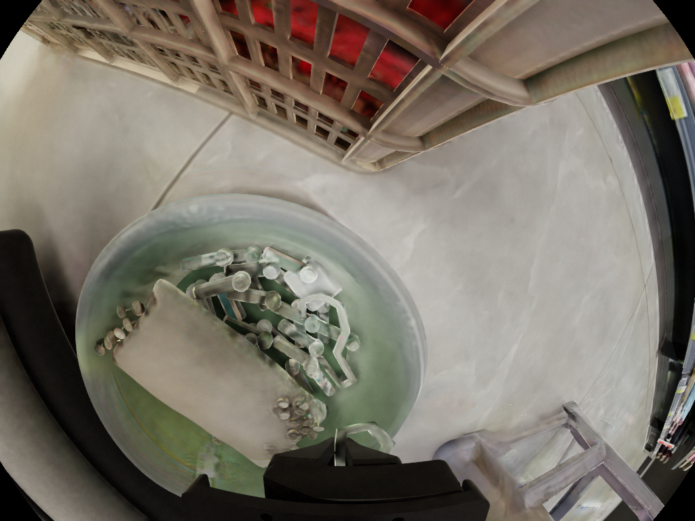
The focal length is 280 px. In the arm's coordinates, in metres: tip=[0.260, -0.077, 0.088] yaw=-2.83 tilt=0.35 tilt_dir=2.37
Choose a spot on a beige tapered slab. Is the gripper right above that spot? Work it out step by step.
Beige tapered slab: at (180, 353)
Where the gripper would land: (324, 368)
Error right in the picture ≈ -0.115 m
Error up in the picture ≈ 0.047 m
Picture right, in the arm's axes = (cos(yaw), sin(yaw)) = (cos(-2.83), sin(-2.83)) = (-0.952, -0.307)
Picture up, in the arm's axes = (-sin(yaw), cos(yaw)) = (0.307, -0.952)
Move = error right × picture right + error up × picture up = -0.115 × (-0.952, -0.307) + 0.047 × (0.307, -0.952) = (0.124, -0.009) m
Goal = tip + move = (0.260, -0.077) + (0.124, -0.009) = (0.384, -0.086) m
Length of the move = √(0.124² + (-0.009)²) = 0.124 m
Lined up (within 0.02 m)? 0.124 ≥ 0.02, so no
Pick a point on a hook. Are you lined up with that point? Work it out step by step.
Hook: at (346, 330)
Where the gripper would land: (324, 368)
Error right in the picture ≈ 0.019 m
Error up in the picture ≈ 0.045 m
Picture right, in the arm's axes = (cos(yaw), sin(yaw)) = (cos(-2.83), sin(-2.83)) = (-0.952, -0.307)
Picture up, in the arm's axes = (-sin(yaw), cos(yaw)) = (0.307, -0.952)
Move = error right × picture right + error up × picture up = 0.019 × (-0.952, -0.307) + 0.045 × (0.307, -0.952) = (-0.004, -0.049) m
Goal = tip + move = (0.260, -0.077) + (-0.004, -0.049) = (0.256, -0.126) m
Length of the move = √((-0.004)² + (-0.049)²) = 0.049 m
Lined up (within 0.02 m)? 0.049 ≥ 0.02, so no
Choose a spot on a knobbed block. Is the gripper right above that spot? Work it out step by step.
Knobbed block: at (308, 366)
Where the gripper would land: (324, 368)
Error right in the picture ≈ -0.016 m
Error up in the picture ≈ 0.012 m
Picture right, in the arm's axes = (cos(yaw), sin(yaw)) = (cos(-2.83), sin(-2.83)) = (-0.952, -0.307)
Picture up, in the arm's axes = (-sin(yaw), cos(yaw)) = (0.307, -0.952)
Move = error right × picture right + error up × picture up = -0.016 × (-0.952, -0.307) + 0.012 × (0.307, -0.952) = (0.019, -0.007) m
Goal = tip + move = (0.260, -0.077) + (0.019, -0.007) = (0.279, -0.084) m
Length of the move = √(0.019² + (-0.007)²) = 0.02025 m
Lined up (within 0.02 m)? 0.02025 ≥ 0.02, so no
